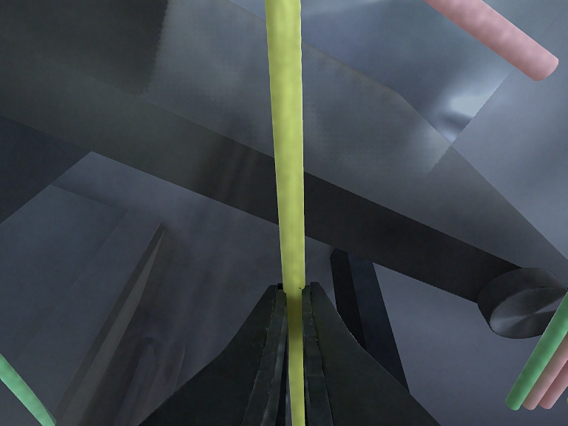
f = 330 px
What three-part shift, in the hand's frame, reaches the green rod at pixel (549, 343)? Tell me briefly. -> 104 mm right, 42 mm down and 23 mm forward from the fingertips.
where's the pink rod at pixel (484, 24) from the tool tip, lateral vertical and depth
Tell me briefly. -> 40 mm right, 70 mm up and 13 mm forward in the gripper frame.
